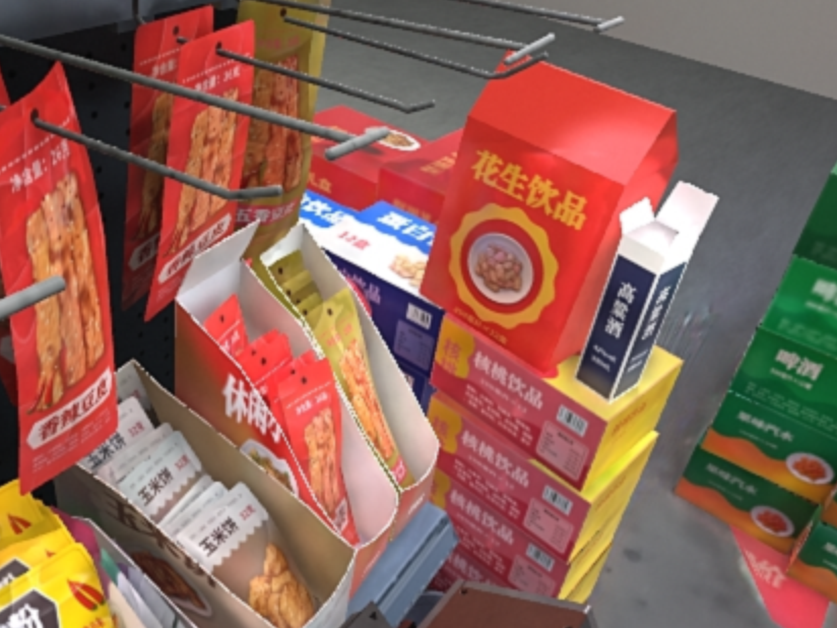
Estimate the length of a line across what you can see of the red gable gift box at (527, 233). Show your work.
True size ~ 36.8 cm
Opposite edges: (481, 334), (599, 82)
Apparent size = sqrt((599 - 481)**2 + (334 - 82)**2) = 278 px
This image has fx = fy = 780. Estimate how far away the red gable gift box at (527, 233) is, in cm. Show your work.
Depth = focal length * true size / apparent size = 780 * 36.8 / 278 = 103.3 cm
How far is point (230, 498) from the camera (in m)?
0.607
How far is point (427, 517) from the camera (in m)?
0.732
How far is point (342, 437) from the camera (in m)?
0.667
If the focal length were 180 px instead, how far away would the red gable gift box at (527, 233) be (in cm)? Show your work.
Depth = focal length * true size / apparent size = 180 * 36.8 / 278 = 23.8 cm
